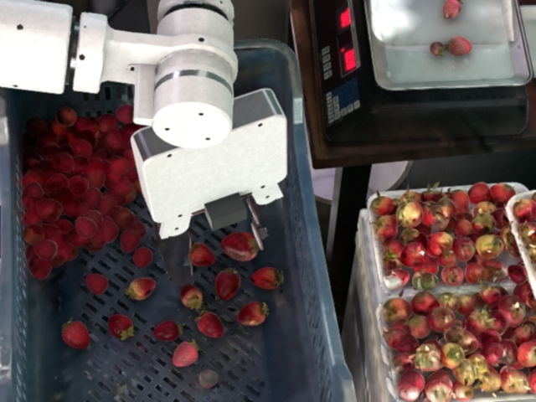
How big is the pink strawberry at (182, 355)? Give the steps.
Real size: about 3.8 cm
Opposite edges: (173, 363), (197, 345)
Size in the image = sqrt((197 - 173)^2 + (363 - 345)^2) = 30 px
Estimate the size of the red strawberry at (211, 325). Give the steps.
Real size: about 3.9 cm
Opposite edges: (200, 314), (221, 336)
Size in the image = sqrt((221 - 200)^2 + (336 - 314)^2) = 30 px
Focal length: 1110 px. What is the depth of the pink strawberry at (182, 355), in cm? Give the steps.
Depth = focal length * real size / size in the image = 1110 * 3.8 / 30 = 140.6 cm
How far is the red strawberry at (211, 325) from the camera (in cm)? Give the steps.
Depth = focal length * real size / size in the image = 1110 * 3.9 / 30 = 144.3 cm
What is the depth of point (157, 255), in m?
1.500
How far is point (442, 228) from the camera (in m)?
1.389
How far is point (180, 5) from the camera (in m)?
0.936
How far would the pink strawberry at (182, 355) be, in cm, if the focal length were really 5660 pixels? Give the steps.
Depth = focal length * real size / size in the image = 5660 * 3.8 / 30 = 716.9 cm
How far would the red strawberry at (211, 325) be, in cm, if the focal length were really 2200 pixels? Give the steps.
Depth = focal length * real size / size in the image = 2200 * 3.9 / 30 = 286.0 cm
